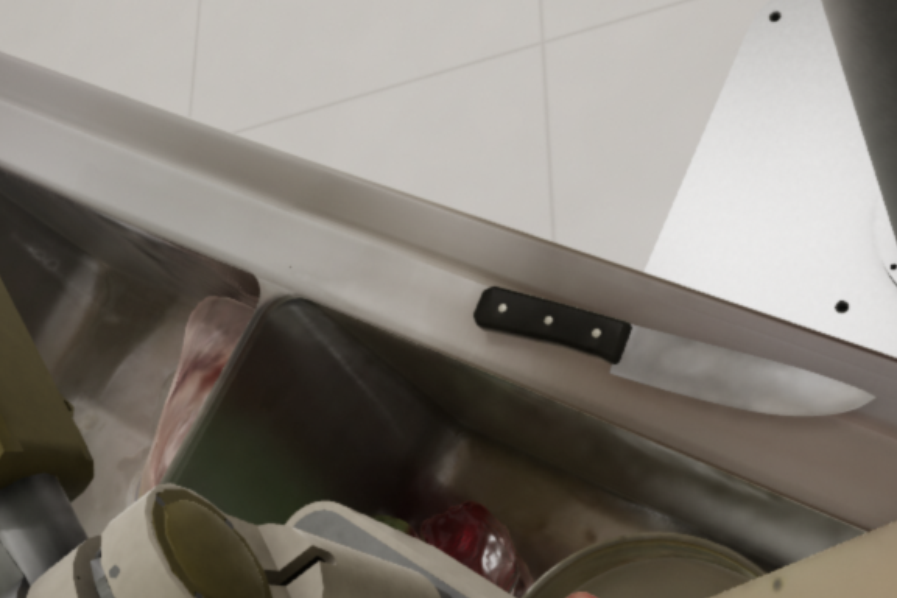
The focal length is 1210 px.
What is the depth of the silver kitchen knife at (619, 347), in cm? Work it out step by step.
Physical span ≈ 22.7 cm
Opposite edges: (475, 308), (849, 411)
Span in the image = sqrt((849 - 475)^2 + (411 - 308)^2) = 388 px
Distance from the camera = focal length * physical span / span in the image = 1210 * 22.7 / 388 = 70.8 cm
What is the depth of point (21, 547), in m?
0.33
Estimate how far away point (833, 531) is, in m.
0.66
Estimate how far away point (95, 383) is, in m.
1.25
